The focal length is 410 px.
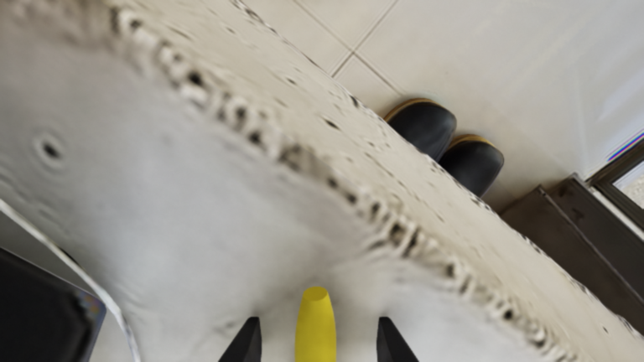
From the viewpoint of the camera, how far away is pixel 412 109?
620mm

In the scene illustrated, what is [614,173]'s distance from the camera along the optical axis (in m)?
0.719

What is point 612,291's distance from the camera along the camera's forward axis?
1.770ft

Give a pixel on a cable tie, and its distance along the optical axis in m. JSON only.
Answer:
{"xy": [131, 341], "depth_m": 0.129}

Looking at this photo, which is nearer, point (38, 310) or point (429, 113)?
point (38, 310)

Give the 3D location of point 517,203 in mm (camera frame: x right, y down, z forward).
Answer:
(365, 41, 761)

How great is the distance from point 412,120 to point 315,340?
54.3cm

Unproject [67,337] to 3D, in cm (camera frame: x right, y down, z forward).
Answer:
(-6.5, 4.0, 10.4)

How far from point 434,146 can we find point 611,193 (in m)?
0.337

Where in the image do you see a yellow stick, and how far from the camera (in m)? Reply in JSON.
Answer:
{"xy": [313, 322], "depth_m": 0.108}

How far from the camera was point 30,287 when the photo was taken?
0.350ft

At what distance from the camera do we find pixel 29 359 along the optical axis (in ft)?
0.307

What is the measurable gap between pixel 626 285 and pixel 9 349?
647mm

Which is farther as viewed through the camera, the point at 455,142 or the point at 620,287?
the point at 455,142

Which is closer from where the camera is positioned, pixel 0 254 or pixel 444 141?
pixel 0 254

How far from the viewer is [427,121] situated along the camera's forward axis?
61.7 centimetres

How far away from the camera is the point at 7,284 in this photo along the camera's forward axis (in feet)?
0.338

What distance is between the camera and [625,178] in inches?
27.77
